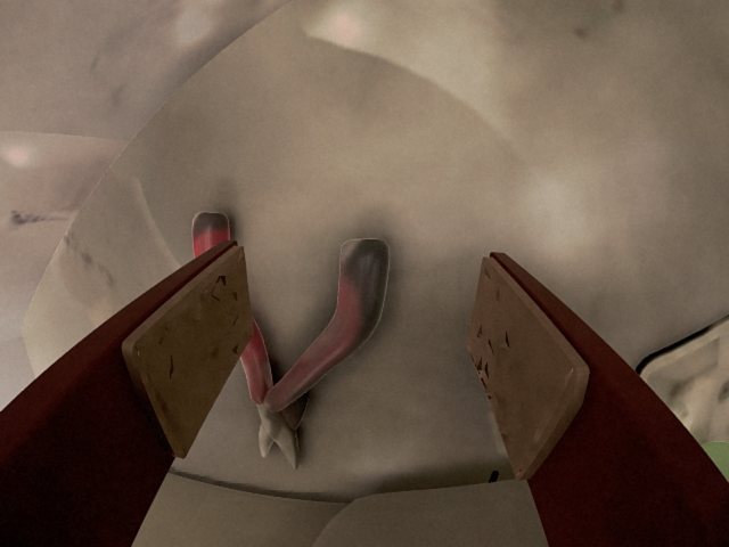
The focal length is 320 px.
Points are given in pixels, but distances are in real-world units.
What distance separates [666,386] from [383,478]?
12.4cm

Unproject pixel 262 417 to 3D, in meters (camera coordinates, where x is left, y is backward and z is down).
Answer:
(0.046, -0.129, 0.064)

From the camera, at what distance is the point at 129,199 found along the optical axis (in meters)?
0.162

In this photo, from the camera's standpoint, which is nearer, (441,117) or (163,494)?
(441,117)

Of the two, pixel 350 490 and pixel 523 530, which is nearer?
pixel 523 530

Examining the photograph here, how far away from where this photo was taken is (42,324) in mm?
313

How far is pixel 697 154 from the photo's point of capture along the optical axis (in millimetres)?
63

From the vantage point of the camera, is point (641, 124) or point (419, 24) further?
point (419, 24)

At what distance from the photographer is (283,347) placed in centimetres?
13.1

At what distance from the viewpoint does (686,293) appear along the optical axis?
0.072 meters

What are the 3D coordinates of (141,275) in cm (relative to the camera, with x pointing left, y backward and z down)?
(13.7, -16.5, 0.1)

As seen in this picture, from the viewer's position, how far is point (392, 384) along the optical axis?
116 mm

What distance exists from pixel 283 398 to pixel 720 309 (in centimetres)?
17.6

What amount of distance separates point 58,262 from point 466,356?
39.2cm

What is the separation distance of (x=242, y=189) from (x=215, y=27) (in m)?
0.126

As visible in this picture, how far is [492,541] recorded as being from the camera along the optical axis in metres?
0.065

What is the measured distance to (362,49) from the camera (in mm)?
100

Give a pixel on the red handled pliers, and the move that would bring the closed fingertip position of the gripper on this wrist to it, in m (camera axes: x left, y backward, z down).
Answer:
[355,290], offset (0.002, -0.030, 0.000)
